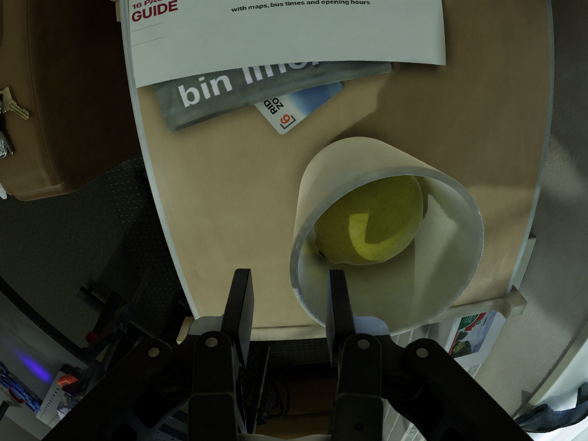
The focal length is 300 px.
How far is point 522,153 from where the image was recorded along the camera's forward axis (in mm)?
199

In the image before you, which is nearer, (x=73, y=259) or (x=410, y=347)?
(x=410, y=347)

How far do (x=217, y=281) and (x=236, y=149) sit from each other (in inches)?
4.74

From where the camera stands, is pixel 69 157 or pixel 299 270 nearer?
pixel 299 270

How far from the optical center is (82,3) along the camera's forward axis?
201mm

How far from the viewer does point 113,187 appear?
0.94 metres

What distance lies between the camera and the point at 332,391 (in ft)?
3.81

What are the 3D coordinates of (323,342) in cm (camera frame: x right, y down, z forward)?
(13.5, 55.8, 127.8)

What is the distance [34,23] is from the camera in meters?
0.15

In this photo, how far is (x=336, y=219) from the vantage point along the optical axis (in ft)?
0.52

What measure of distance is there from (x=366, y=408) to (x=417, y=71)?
0.655ft

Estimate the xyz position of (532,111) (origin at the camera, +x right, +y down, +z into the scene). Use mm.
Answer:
(201, -92, 182)

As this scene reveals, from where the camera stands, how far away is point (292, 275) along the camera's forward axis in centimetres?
12.5

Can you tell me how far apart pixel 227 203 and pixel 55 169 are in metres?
0.17

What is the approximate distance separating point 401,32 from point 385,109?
0.182 feet

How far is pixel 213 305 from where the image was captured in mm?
269

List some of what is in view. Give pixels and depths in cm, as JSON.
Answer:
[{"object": "travel card", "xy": [280, 118], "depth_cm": 19.0}, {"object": "keys", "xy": [7, 96], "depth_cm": 16.4}]
